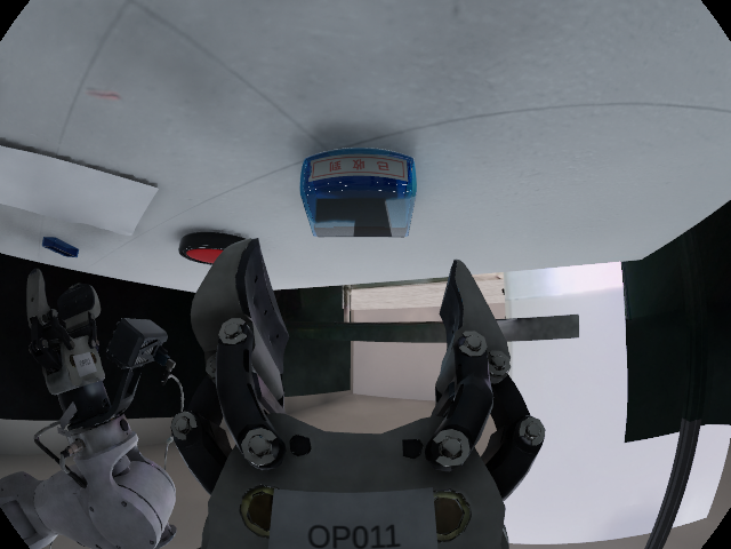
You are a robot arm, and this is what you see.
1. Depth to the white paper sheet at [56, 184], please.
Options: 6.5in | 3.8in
3.8in
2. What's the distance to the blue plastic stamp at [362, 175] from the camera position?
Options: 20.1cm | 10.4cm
10.4cm
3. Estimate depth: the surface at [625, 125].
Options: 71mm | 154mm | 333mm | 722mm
71mm
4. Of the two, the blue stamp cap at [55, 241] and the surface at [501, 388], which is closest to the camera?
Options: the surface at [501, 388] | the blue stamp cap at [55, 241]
the surface at [501, 388]
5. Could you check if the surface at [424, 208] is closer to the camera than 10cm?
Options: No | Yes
No
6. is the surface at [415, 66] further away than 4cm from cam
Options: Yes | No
Yes
